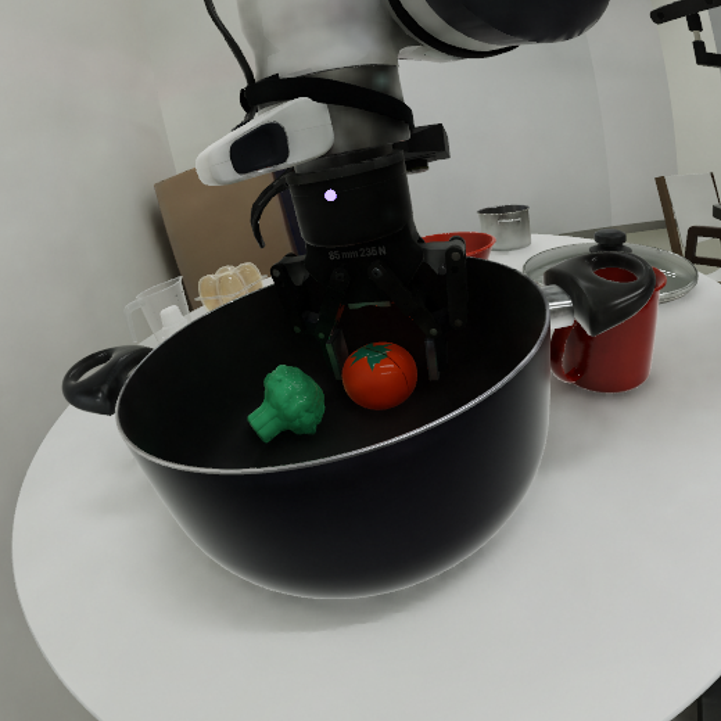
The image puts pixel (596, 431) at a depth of 24 centimeters.
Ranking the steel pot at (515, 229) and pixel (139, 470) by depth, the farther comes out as the steel pot at (515, 229).
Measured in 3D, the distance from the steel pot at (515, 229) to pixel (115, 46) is 134 centimeters.
